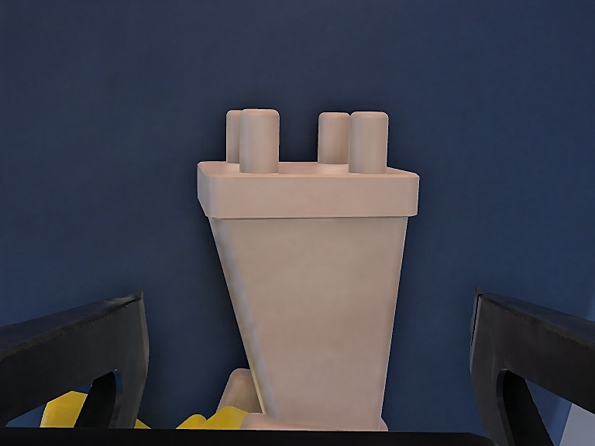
How far does the point at [211, 194] sit from the yellow beige toy near [297, 302]? Give it in centimetres.
around 2.6 centimetres
I need to know which of the yellow beige toy near [297, 302] and the point at [472, 153] is farther from the camera.
the point at [472, 153]
Tell me how far into the scene the point at [285, 154] sits, measured from the camera. Give it in centimetres.
around 14.6 centimetres
Is the point at [211, 194] set back farther from the camera than the point at [366, 90]?
no
Distance, the point at [285, 154] to the point at [297, 189]? Give it in centimetres.
around 3.5 centimetres
Can you tell if the point at [297, 189] is closer to the camera than the point at [495, 188]?
yes
How far does the point at [202, 420] lie from the point of view of this shot? Give it in centimetres.
around 14.4 centimetres
